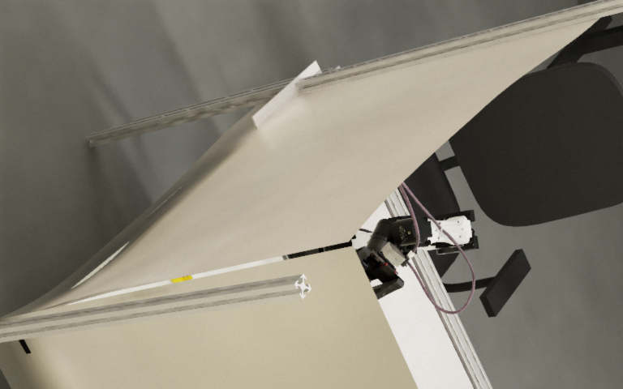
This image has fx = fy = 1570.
(1) Depth estimate for the surface at 112,7, please. [m]
Solution: 4.51 m
(2) Under 2 m from the camera, the surface at 138,265?
Solution: no
(3) Give the depth of the surface at 583,27 relative to the camera. [m]
Solution: 3.32 m
(4) Now determine: the surface at 352,283 or the surface at 577,171, which is farther from the camera?
Solution: the surface at 577,171
